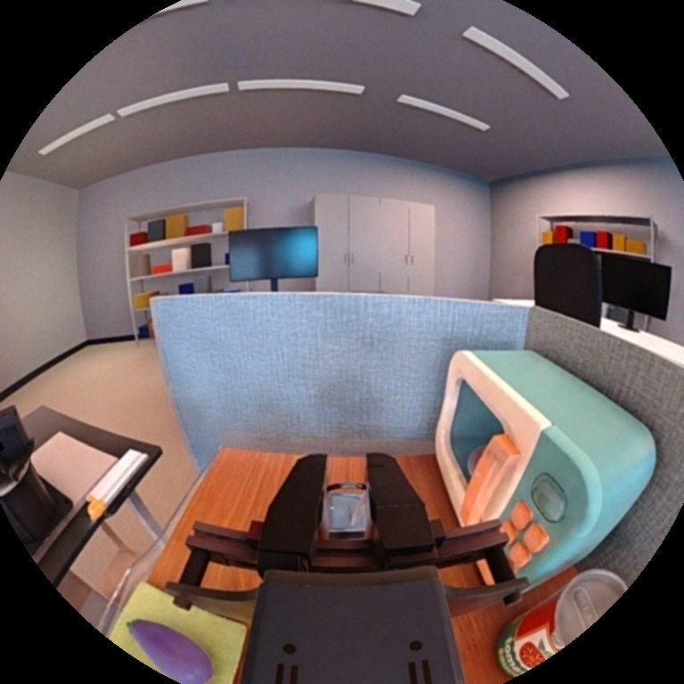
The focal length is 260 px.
As for the point at (581, 395) and the point at (272, 284), the farther away is the point at (272, 284).
The camera depth at the teal toy microwave near (531, 442) is 13 cm.
Measured point to point, the teal toy microwave near (531, 442) and the point at (581, 395) are 7 cm apart.
The camera sees the point at (379, 382) at a depth of 36 cm.
